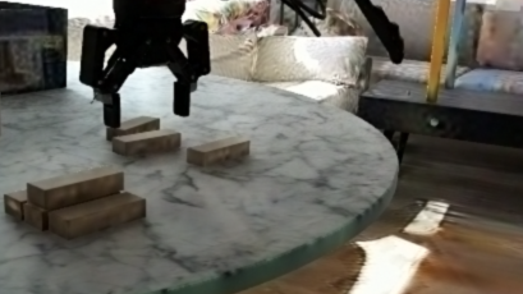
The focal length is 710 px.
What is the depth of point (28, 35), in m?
1.004
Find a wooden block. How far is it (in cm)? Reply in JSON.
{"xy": [129, 146], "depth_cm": 73.3}
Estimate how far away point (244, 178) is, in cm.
68.4
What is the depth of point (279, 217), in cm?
58.4
